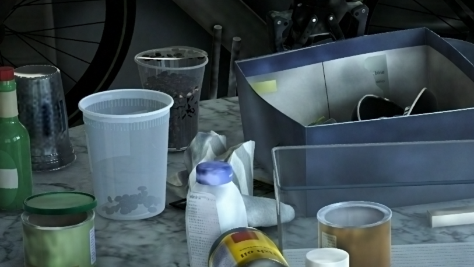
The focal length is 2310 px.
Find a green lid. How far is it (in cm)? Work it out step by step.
Pixel: (81, 200)
Endpoints: (22, 203), (97, 203)
Size in the image = 97 - 22 = 75 px
Actual size ≈ 8.6 cm
Distance = focal length * actual size / size in the image = 2310 * 8.6 / 75 = 264.9 cm
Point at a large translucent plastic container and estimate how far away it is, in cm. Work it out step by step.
Pixel: (130, 187)
Endpoints: (125, 88), (125, 220)
Size in the image = 220 - 88 = 132 px
Actual size ≈ 16.9 cm
Distance = focal length * actual size / size in the image = 2310 * 16.9 / 132 = 295.8 cm
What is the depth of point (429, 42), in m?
3.090
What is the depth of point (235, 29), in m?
4.956
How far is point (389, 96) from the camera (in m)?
3.115
